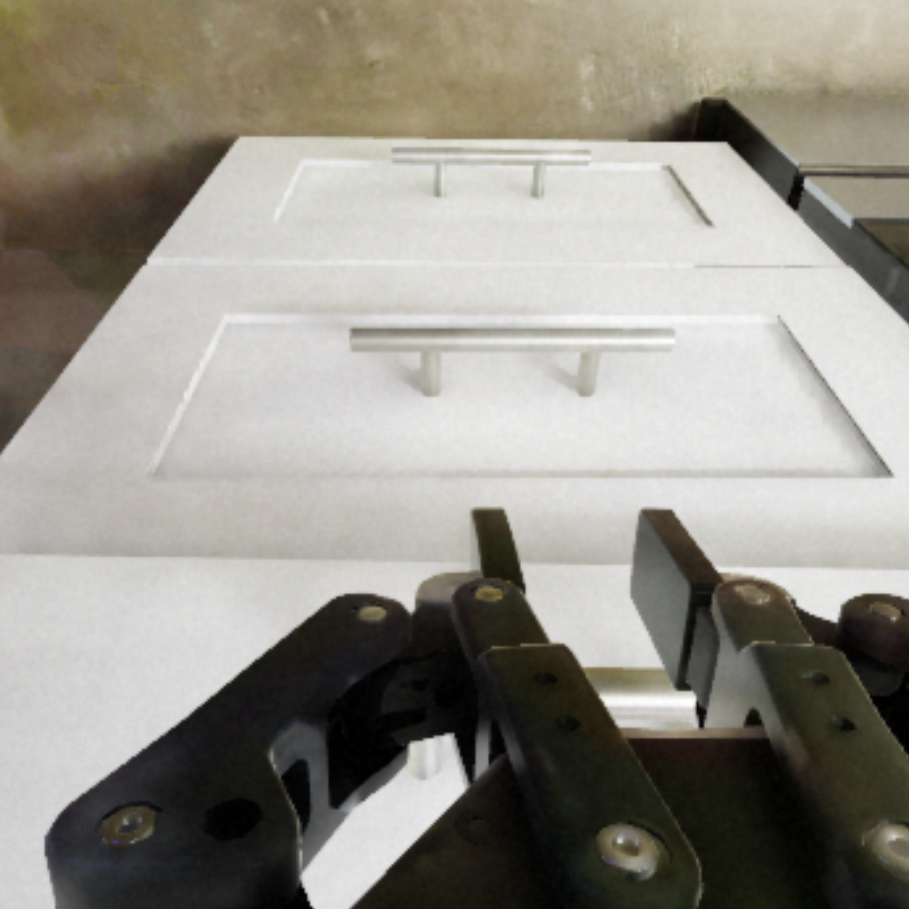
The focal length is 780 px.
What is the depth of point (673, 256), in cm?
51.1
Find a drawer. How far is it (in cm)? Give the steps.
Location: (516, 190)
Opposite edges: (192, 200), (785, 203)
Span in the image = √((785 − 192)² + (203 − 200)²) = 593 px
True span ≈ 44.6 cm
Distance = focal length × true span / span in the image = 780 × 44.6 / 593 = 58.7 cm
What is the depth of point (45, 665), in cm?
21.8
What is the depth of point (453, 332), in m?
0.362
